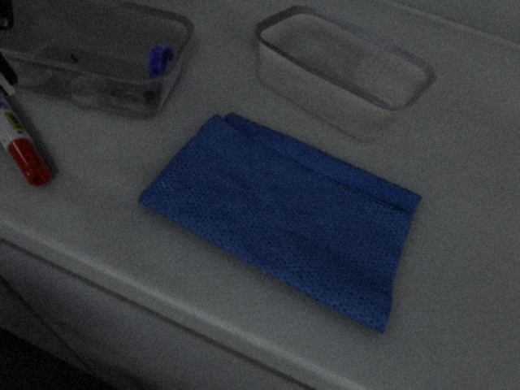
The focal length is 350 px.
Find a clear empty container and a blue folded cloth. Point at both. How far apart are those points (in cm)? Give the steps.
Clear empty container: pixel (307, 54), depth ≈ 43.0 cm
Blue folded cloth: pixel (275, 196), depth ≈ 28.7 cm
Gap in the image plane ≈ 17.7 cm
Depth gap = 43.0 − 28.7 = 14.3 cm
Straight-line distance = √(gap in the image plane² + depth gap²) = √(17.7² + 14.3²) = 22.8 cm
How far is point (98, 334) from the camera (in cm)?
42.7
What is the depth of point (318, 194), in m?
0.295
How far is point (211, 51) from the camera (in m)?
0.410
